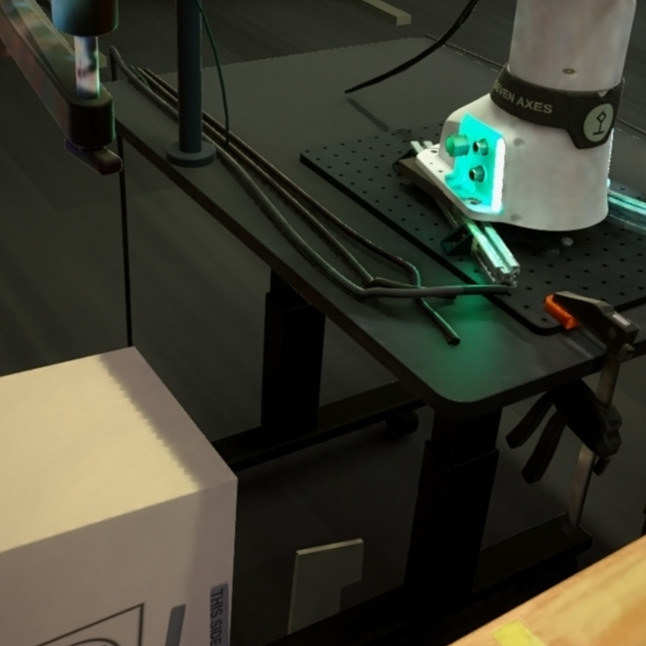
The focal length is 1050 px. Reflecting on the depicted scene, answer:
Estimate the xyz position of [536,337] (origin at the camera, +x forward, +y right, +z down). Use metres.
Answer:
(0.961, 0.196, 0.013)

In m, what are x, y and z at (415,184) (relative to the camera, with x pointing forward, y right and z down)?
(1.161, 0.103, -0.154)

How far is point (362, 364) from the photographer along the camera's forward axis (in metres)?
2.193

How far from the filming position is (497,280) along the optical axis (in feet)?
3.312

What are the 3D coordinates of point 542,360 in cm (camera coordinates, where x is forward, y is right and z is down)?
(93.0, 19.5, 3.3)

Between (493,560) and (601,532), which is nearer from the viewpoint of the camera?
(493,560)

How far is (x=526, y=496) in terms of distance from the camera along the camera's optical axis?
6.149 ft

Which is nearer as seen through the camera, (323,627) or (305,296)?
(305,296)

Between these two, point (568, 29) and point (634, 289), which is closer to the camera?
point (568, 29)

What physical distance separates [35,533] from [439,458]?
0.519 metres

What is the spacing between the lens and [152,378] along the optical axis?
146.0 cm

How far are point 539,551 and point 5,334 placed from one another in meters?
1.219

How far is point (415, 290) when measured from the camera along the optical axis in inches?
37.79

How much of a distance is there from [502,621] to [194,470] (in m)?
0.684

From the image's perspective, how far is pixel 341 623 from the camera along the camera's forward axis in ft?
4.832

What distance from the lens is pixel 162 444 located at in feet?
4.389

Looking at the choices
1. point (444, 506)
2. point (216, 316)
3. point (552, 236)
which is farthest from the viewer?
point (216, 316)

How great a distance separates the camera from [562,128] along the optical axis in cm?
101.0

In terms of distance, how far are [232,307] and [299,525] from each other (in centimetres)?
70.8

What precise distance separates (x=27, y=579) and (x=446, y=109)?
814 mm

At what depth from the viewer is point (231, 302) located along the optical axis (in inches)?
93.45

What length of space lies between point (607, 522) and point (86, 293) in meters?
1.239

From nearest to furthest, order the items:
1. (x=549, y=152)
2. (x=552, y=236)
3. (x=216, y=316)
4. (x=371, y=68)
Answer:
(x=549, y=152) → (x=552, y=236) → (x=371, y=68) → (x=216, y=316)
